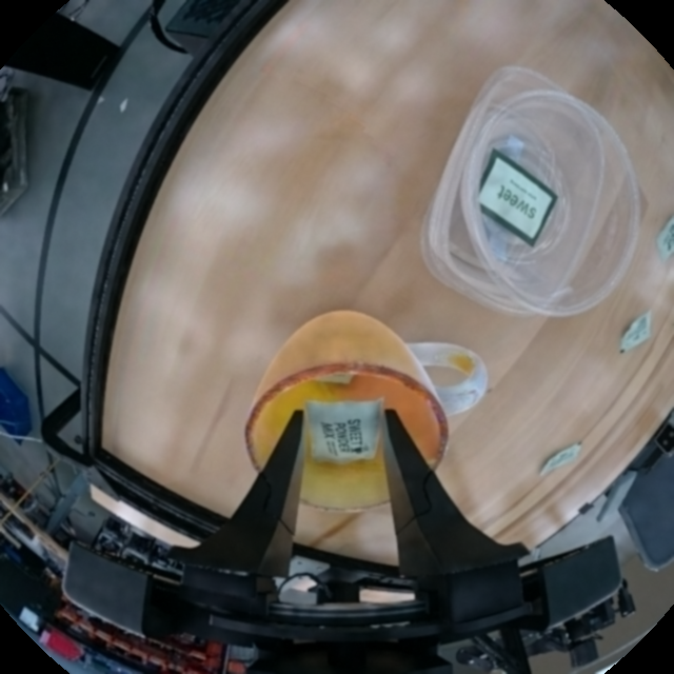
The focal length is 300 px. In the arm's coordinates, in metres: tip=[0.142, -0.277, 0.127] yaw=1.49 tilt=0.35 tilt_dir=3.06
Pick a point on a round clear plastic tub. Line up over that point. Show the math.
Round clear plastic tub: at (575, 243)
Going straight down, the gripper lands at: (342, 354)
Offset right in the picture ≈ 0.141 m
Offset up in the picture ≈ 0.079 m
Picture right, in the arm's axes = (cos(yaw), sin(yaw)) = (cos(1.49), sin(1.49)) = (0.081, 0.997)
Picture up, in the arm's axes = (-sin(yaw), cos(yaw)) = (-0.997, 0.081)
Move = offset right × picture right + offset up × picture up = 0.141 × (0.081, 0.997) + 0.079 × (-0.997, 0.081) = (-0.067, 0.147) m
New position = tip + move = (0.142, -0.277) + (-0.067, 0.147) = (0.075, -0.130) m
Distance to move = √((-0.067)² + 0.147²) = 0.162 m
Already lined up (within 0.02 m)? 0.162 ≥ 0.02, so no
